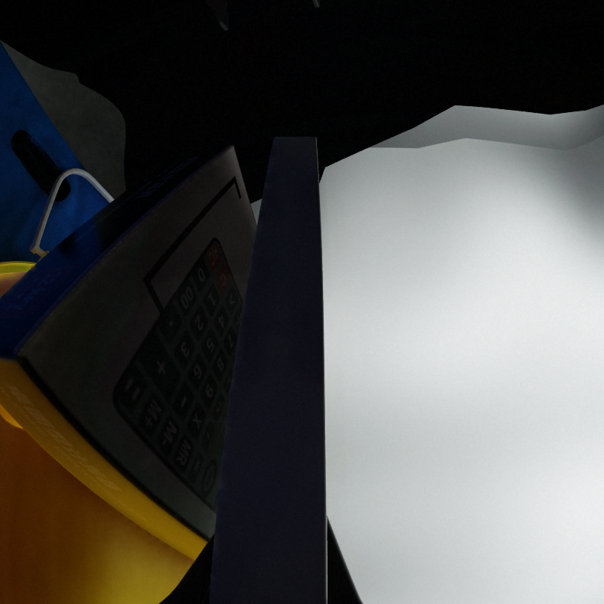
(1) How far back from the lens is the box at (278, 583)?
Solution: 4.8cm from the camera.
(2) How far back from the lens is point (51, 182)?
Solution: 23.6cm from the camera.
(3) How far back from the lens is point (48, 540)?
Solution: 9.2cm from the camera.
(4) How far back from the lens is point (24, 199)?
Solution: 21.0cm from the camera.
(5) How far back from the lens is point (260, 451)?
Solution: 6.4cm from the camera.
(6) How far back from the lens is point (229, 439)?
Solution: 6.6cm from the camera.
